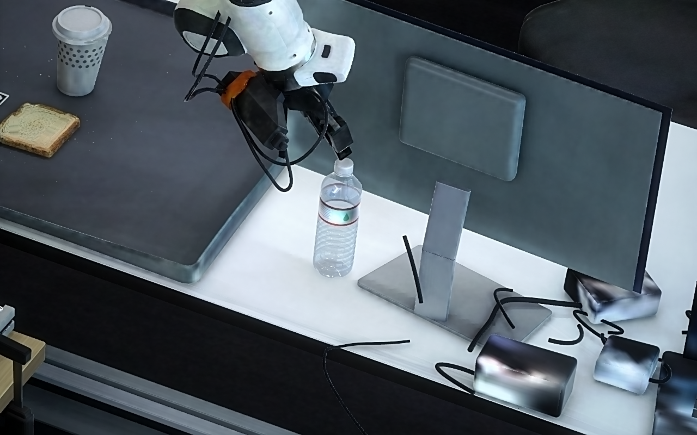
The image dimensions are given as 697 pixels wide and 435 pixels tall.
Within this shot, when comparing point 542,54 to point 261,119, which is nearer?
point 261,119

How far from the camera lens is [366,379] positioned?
4.924 m

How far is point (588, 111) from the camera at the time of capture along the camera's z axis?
3689 mm

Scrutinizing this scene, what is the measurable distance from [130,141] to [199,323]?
0.883m

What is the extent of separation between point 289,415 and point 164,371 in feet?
0.798

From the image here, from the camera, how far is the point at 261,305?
3908 millimetres

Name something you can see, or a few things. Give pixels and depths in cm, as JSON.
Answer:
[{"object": "dark glossy box", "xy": [509, 366], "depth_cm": 375.3}, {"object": "clear water bottle", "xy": [343, 230], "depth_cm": 390.9}, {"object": "paper cup", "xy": [79, 70], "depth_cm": 421.8}, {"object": "bread slice", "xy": [73, 120], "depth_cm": 418.9}]

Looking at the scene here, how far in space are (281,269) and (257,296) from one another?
72 millimetres

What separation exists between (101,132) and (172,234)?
0.869 ft

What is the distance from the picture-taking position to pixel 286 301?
3920mm

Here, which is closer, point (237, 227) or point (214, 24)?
point (214, 24)

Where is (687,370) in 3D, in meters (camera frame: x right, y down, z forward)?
(0.477, 0.215, 3.860)

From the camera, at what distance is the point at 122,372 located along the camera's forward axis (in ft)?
13.041

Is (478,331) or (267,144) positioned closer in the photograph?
(267,144)

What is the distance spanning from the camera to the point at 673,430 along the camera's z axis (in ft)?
12.323

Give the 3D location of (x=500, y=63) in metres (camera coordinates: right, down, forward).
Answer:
(0.206, -0.208, 3.716)

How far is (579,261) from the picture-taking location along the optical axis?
151.43 inches

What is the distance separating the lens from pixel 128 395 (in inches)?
155.00
